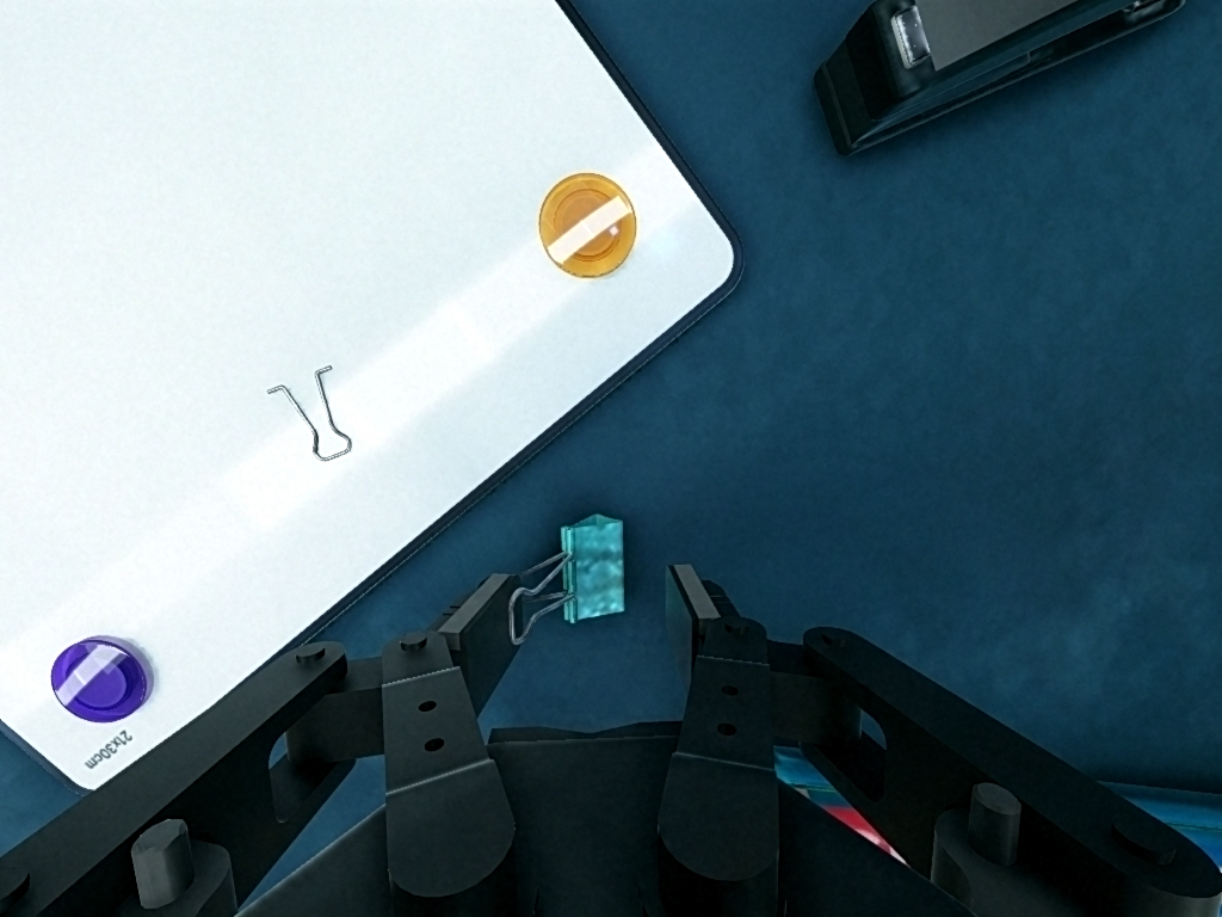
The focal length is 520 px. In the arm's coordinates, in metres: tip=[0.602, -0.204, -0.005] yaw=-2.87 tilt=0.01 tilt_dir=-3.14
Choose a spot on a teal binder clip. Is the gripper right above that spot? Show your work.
Teal binder clip: at (603, 580)
Where the gripper would land: (591, 574)
Error right in the image ≈ 0.003 m
Error up in the image ≈ -0.003 m
Image right, in the arm's axes = (cos(yaw), sin(yaw)) = (cos(-2.87), sin(-2.87)) = (-0.963, -0.268)
Image up, in the arm's axes = (-sin(yaw), cos(yaw)) = (0.268, -0.963)
Move = error right * image right + error up * image up = 0.003 * (-0.963, -0.268) + (-0.003) * (0.268, -0.963) = (-0.004, 0.002) m
Target = tip + move = (0.602, -0.204) + (-0.004, 0.002) = (0.598, -0.202) m
Length of the move = sqrt((-0.004)^2 + 0.002^2) = 0.004 m
Lined up (within 0.02 m)? 0.004 < 0.02, so yes
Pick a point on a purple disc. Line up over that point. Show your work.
Purple disc: at (116, 691)
Where the gripper would land: (591, 574)
Error right in the image ≈ -0.161 m
Error up in the image ≈ -0.037 m
Image right, in the arm's axes = (cos(yaw), sin(yaw)) = (cos(-2.87), sin(-2.87)) = (-0.963, -0.268)
Image up, in the arm's axes = (-sin(yaw), cos(yaw)) = (0.268, -0.963)
Move = error right * image right + error up * image up = -0.161 * (-0.963, -0.268) + (-0.037) * (0.268, -0.963) = (0.145, 0.079) m
Target = tip + move = (0.602, -0.204) + (0.145, 0.079) = (0.747, -0.125) m
Length of the move = sqrt(0.145^2 + 0.079^2) = 0.165 m
Lined up before moving (within 0.02 m)? 0.165 >= 0.02, so no
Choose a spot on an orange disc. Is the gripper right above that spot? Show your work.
Orange disc: at (578, 207)
Where the gripper would land: (591, 574)
Error right in the image ≈ -0.002 m
Error up in the image ≈ 0.116 m
Image right, in the arm's axes = (cos(yaw), sin(yaw)) = (cos(-2.87), sin(-2.87)) = (-0.963, -0.268)
Image up, in the arm's axes = (-sin(yaw), cos(yaw)) = (0.268, -0.963)
Move = error right * image right + error up * image up = -0.002 * (-0.963, -0.268) + 0.116 * (0.268, -0.963) = (0.033, -0.111) m
Target = tip + move = (0.602, -0.204) + (0.033, -0.111) = (0.635, -0.315) m
Length of the move = sqrt(0.033^2 + (-0.111)^2) = 0.116 m
Lined up (within 0.02 m)? 0.116 >= 0.02, so no
